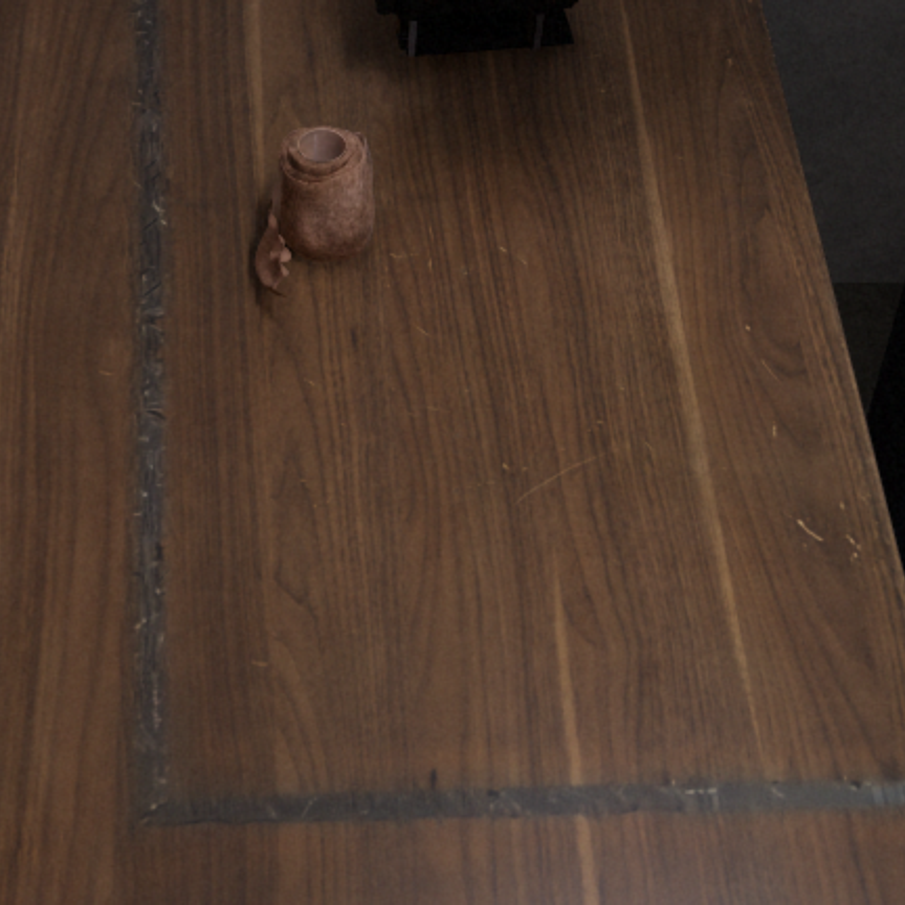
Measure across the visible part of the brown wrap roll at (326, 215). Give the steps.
Actual size ~ 7.3 cm
Opposite edges: (270, 203), (372, 226)
Apparent size = sqrt((372 - 270)**2 + (226 - 203)**2) = 105 px
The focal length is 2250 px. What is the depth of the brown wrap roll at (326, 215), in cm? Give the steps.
Depth = focal length * actual size / apparent size = 2250 * 7.3 / 105 = 156.4 cm
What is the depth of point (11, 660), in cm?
133.0
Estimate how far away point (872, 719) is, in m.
1.33
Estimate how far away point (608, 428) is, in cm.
146.5
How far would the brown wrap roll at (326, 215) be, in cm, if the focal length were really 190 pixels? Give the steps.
Depth = focal length * actual size / apparent size = 190 * 7.3 / 105 = 13.2 cm
